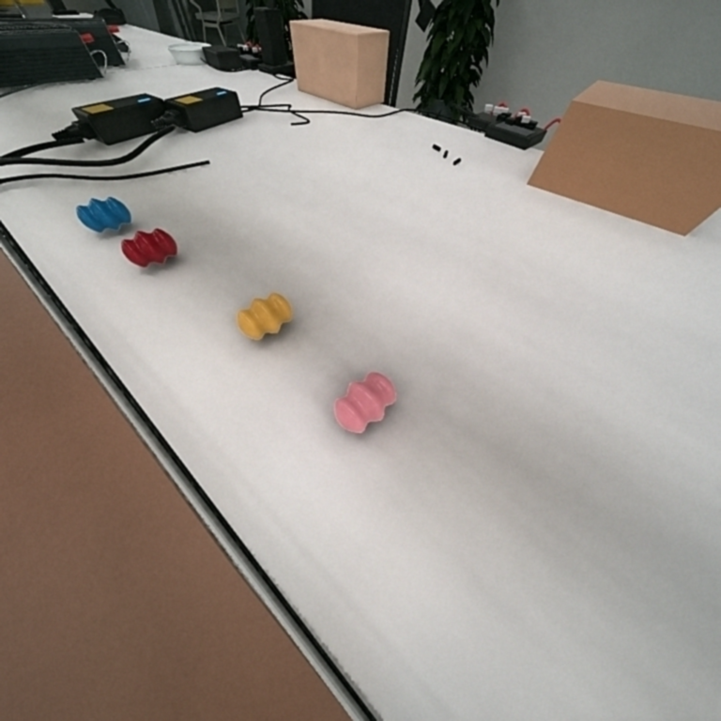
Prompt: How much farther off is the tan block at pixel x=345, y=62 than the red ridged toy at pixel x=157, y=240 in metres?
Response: ~0.232 m.

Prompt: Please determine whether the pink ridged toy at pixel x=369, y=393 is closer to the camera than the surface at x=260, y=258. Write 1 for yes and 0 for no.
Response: 1

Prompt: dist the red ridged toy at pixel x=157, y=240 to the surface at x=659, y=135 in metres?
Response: ~0.483 m.

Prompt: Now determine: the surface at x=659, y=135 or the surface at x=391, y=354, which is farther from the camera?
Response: The surface at x=659, y=135.

